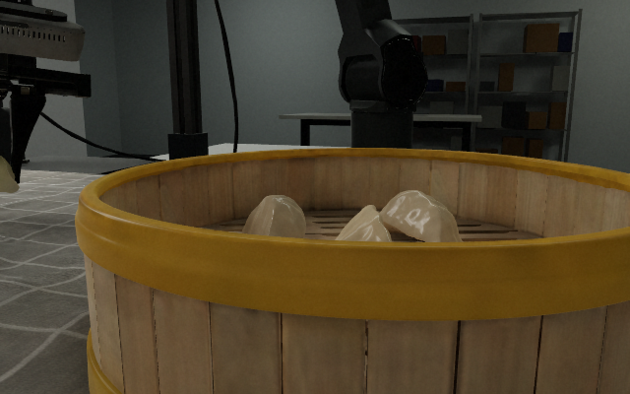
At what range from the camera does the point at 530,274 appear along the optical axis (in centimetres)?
10.2

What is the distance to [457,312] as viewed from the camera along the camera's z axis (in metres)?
0.101

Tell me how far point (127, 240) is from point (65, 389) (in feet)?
0.260

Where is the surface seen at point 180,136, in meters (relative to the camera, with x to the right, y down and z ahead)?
(-0.191, -0.086, 0.710)

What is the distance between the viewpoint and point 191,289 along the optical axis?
4.42 inches

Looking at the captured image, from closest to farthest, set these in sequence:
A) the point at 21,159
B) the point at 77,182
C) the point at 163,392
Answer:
the point at 163,392 < the point at 21,159 < the point at 77,182

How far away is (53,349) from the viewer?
0.625 ft

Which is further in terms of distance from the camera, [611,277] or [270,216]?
[270,216]

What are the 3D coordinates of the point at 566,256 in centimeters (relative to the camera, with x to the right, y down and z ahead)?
(5.3, 1.2, 10.4)

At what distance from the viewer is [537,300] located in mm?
103

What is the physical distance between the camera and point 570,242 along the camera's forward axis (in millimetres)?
105

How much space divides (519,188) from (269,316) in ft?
0.659

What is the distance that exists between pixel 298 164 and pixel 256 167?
0.027m

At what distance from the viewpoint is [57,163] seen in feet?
2.600

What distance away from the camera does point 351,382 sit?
106mm

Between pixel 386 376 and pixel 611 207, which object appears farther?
pixel 611 207

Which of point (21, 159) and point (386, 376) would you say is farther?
point (21, 159)

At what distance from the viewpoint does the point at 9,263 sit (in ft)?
0.976

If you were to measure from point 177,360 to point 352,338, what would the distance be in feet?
0.150

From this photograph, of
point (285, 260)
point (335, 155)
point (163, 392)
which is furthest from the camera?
point (335, 155)

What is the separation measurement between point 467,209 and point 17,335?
0.233m

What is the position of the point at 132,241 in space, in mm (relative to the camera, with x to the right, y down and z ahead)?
(-45, 11, 123)

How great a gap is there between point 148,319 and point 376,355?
0.059 m
